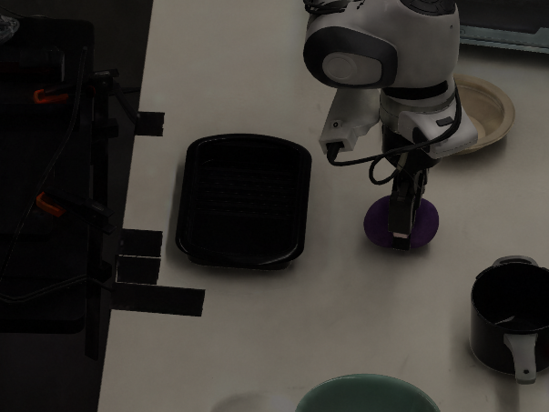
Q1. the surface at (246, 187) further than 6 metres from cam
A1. No

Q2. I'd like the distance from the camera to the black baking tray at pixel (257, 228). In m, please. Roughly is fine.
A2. Roughly 4.4 metres

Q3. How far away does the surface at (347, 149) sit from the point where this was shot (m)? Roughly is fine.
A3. Roughly 4.3 metres

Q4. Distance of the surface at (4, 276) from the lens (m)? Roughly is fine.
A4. Roughly 4.3 metres

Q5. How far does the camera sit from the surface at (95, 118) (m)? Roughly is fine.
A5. Roughly 4.6 metres

